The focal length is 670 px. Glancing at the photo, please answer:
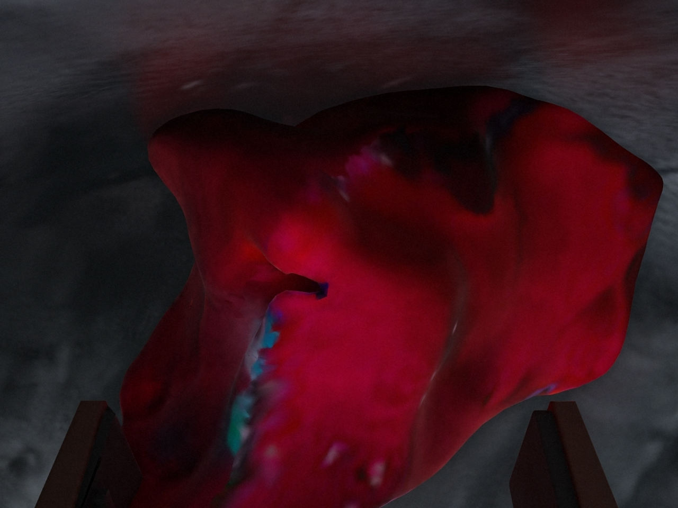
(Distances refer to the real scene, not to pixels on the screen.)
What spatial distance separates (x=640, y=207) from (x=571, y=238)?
0.02 m

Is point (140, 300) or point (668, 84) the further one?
point (140, 300)

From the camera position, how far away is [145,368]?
15.5 centimetres

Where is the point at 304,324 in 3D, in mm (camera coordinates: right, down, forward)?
(-5, 10, 97)

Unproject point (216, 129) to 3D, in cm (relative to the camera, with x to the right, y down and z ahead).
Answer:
(-2.2, -2.2, 12.1)

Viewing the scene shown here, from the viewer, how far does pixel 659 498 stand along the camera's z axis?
15.9 cm

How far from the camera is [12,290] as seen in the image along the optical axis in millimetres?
175

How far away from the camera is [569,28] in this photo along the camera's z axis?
0.09m

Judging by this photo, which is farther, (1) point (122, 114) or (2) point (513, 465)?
(2) point (513, 465)

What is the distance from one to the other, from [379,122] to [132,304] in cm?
9.5

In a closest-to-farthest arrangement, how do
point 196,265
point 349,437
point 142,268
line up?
point 349,437 → point 196,265 → point 142,268

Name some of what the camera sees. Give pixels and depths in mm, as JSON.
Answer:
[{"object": "red garment", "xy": [315, 245], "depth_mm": 93}]

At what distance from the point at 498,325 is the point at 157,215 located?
95 millimetres

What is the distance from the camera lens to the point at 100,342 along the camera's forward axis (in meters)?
0.19

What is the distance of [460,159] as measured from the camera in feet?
0.38

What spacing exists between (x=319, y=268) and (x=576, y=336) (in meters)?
0.08

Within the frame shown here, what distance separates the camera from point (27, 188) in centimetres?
15.1

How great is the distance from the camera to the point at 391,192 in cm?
11.3
